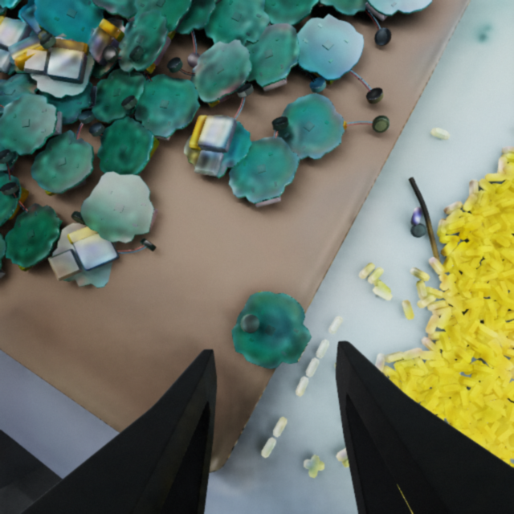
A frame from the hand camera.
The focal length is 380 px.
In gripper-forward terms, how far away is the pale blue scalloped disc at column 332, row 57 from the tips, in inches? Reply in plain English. In the gripper's forward direction, the gap from the tips to the pale blue scalloped disc at column 332, row 57 measures 3.0 in.
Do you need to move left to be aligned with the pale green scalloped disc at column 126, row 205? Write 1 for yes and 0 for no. 1
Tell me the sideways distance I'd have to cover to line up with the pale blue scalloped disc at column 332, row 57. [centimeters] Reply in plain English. The side offset from the fingertips to the pale blue scalloped disc at column 332, row 57 works out to 2.1 cm to the right.
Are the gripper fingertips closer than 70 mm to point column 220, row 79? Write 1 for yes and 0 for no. 0
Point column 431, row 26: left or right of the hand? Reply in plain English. To grasp point column 431, row 26, the jaws have to slide right.
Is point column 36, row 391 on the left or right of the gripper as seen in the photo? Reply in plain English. The side of the gripper that point column 36, row 391 is on is the left.
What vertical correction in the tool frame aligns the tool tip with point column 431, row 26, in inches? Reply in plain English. For the arm to point straight at point column 431, row 26, its up/down shift in the end effector's frame is 3.6 in up.
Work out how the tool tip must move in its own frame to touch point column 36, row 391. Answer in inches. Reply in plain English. The hand-frame displacement from the fingertips to point column 36, row 391 is 4.1 in to the left, 1.9 in down and 1.2 in forward.
